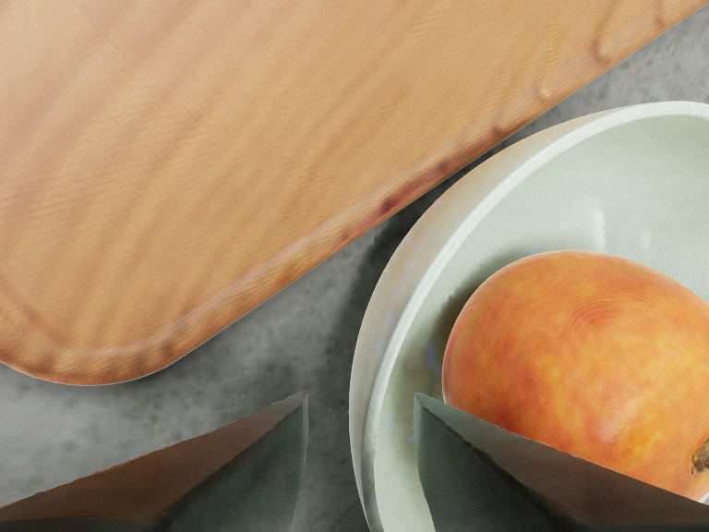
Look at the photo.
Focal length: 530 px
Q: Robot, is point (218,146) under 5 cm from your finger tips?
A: no
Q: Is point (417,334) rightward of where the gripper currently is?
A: yes
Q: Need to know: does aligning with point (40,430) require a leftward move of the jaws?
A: yes
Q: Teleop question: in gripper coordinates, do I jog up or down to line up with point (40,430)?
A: down
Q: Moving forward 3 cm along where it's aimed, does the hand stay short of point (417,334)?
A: yes
